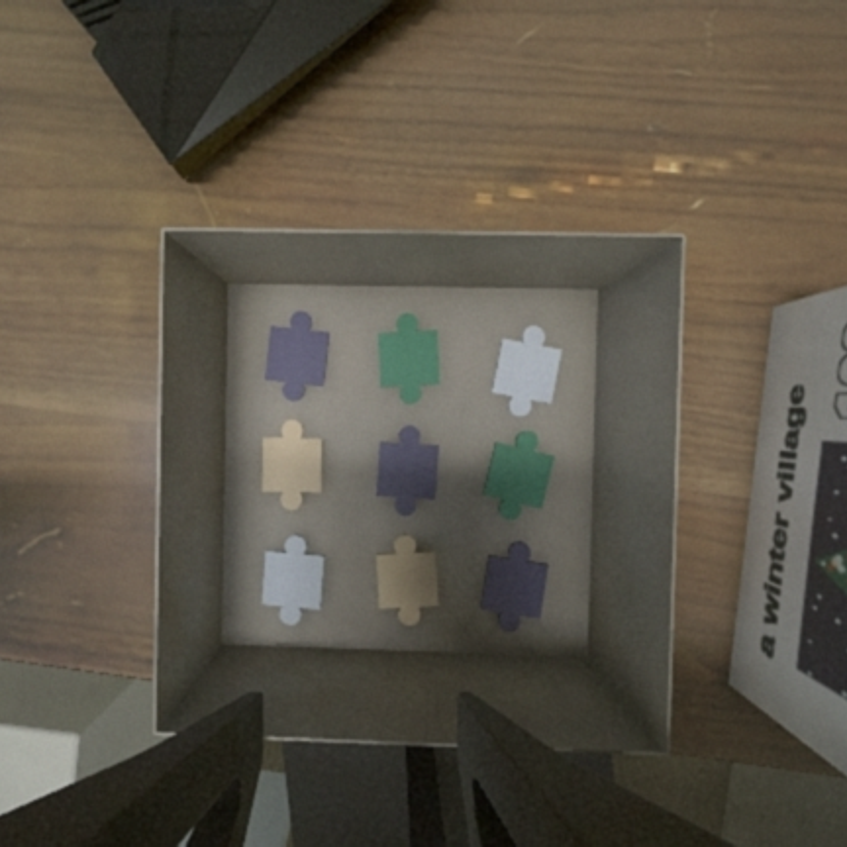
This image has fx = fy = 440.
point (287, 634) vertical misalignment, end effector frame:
2.9 cm down
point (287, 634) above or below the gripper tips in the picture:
above
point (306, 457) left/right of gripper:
left
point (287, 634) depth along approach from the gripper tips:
9.0 cm
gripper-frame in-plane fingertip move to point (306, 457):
2.6 cm to the left, 4.4 cm up
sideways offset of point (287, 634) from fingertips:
3.5 cm to the left
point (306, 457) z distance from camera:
17.7 cm
